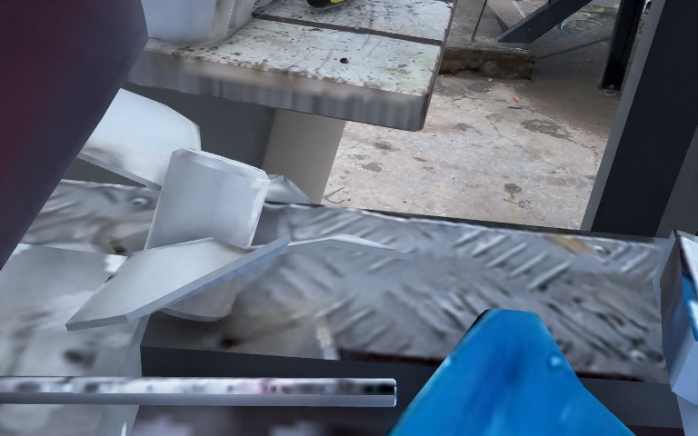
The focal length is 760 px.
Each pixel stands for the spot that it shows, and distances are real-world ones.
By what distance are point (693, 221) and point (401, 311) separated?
1.627 ft

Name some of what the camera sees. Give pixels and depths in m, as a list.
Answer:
- white fan blade (203, 274): 0.192 m

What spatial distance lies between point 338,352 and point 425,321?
0.036 meters

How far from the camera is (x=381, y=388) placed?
0.162 m

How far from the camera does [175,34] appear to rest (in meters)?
0.687

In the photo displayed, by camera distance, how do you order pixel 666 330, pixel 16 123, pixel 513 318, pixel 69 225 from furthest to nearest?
pixel 69 225
pixel 513 318
pixel 666 330
pixel 16 123

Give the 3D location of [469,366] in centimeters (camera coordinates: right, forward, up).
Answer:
(3.5, 22.1, -4.3)

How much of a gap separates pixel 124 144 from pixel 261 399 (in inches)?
4.25

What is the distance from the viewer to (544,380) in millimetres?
221

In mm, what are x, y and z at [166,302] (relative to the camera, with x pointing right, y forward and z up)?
(-42, 176, -20)

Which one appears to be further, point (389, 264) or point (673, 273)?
point (389, 264)

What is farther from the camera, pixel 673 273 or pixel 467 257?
pixel 467 257

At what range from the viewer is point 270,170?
82.7cm

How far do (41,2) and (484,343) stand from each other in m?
0.181

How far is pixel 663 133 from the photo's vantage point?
1.182 meters

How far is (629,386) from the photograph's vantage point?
24.9 centimetres

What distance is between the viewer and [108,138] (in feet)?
0.770

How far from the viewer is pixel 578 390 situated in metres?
0.218
